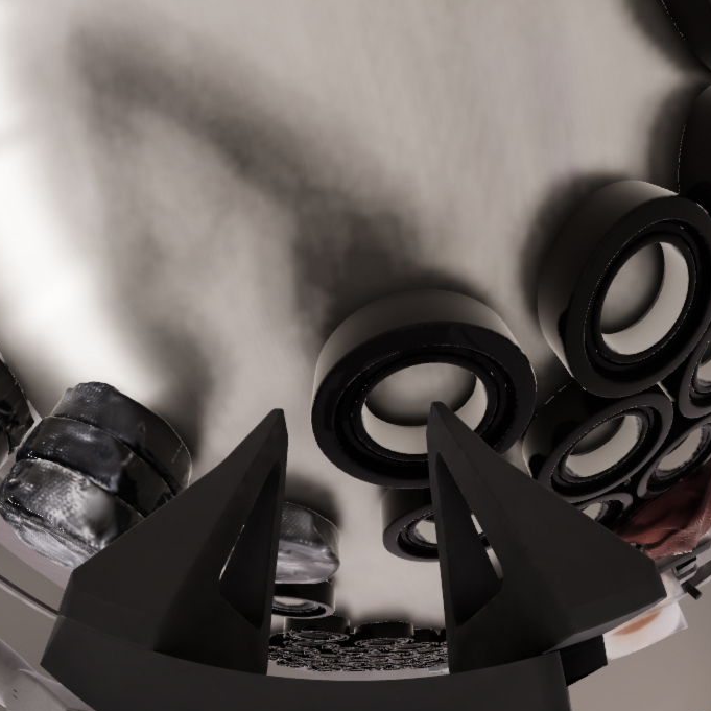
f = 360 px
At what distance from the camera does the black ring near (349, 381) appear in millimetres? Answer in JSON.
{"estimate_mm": 100}
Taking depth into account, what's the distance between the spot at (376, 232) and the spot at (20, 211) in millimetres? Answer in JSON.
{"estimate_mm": 128}
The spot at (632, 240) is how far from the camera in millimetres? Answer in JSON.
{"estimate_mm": 78}
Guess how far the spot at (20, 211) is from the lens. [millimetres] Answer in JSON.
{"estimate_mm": 83}
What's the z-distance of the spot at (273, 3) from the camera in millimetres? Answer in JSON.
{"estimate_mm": 59}
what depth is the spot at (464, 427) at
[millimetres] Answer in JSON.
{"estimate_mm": 85}
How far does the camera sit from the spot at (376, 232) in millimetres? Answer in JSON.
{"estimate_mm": 97}
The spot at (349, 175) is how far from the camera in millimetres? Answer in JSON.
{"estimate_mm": 88}
